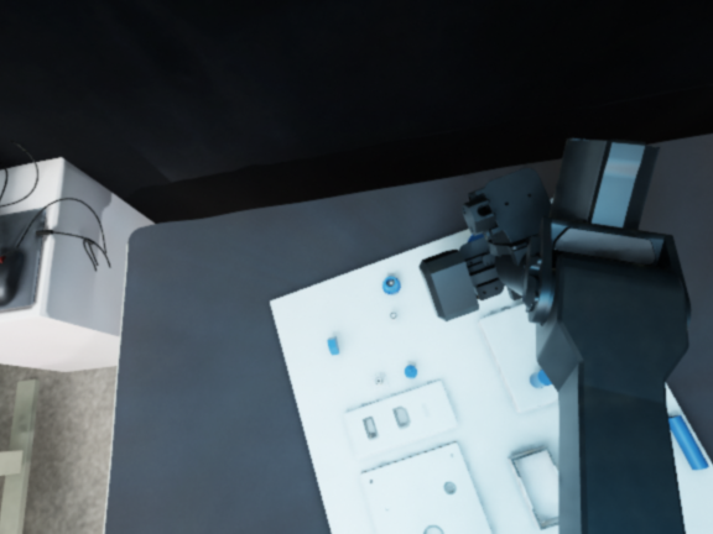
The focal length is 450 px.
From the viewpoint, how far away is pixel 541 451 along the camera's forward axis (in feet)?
1.507

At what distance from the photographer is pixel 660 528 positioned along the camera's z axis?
0.185 m

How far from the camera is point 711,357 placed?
1.607 feet

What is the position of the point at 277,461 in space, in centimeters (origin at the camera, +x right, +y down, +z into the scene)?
(-9.2, 22.6, 51.7)

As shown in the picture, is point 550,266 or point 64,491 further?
point 64,491

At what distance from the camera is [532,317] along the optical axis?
0.274 metres

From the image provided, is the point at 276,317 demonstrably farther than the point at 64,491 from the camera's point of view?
No

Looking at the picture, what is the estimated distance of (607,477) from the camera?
197 mm

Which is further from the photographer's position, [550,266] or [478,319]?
[478,319]

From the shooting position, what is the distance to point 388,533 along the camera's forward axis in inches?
18.31

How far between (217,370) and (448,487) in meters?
0.303

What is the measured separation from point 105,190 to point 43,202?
188mm

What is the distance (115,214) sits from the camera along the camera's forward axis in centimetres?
117.7

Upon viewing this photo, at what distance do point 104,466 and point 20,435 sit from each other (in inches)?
12.96

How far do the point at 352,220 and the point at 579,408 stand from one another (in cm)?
41.9

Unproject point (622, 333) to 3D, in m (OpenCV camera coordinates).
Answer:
(0.135, 0.034, 0.235)

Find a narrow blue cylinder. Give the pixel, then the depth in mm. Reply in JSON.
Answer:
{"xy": [695, 464], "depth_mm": 445}

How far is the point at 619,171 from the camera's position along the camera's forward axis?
28.7 centimetres
